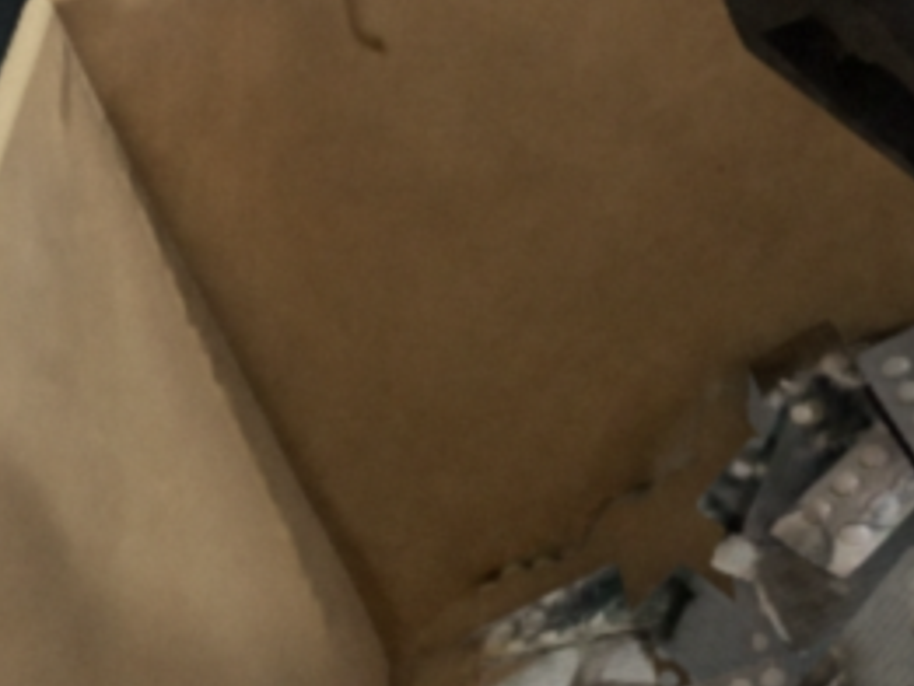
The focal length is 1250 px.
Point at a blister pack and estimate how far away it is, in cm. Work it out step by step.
Position in the image: (866, 488)
Edge pixels: (804, 555), (905, 455)
Span in pixels = sqrt((905 - 804)**2 + (555 - 455)**2) = 142 px
Actual span ~ 4.8 cm
Distance from the camera = focal length * actual span / span in pixels = 1250 * 4.8 / 142 = 42.3 cm
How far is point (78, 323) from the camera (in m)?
0.312
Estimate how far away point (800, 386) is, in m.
0.447
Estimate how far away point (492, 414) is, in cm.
47.3
